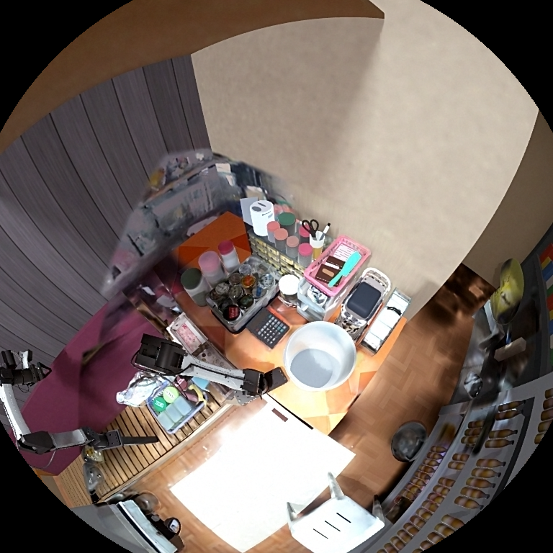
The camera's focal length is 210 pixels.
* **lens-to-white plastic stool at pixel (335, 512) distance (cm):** 59
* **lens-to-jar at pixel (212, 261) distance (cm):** 84
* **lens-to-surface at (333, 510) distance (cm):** 60
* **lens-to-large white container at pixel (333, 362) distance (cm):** 74
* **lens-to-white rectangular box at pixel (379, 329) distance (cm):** 71
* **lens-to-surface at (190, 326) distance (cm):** 102
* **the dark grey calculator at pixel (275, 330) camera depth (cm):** 84
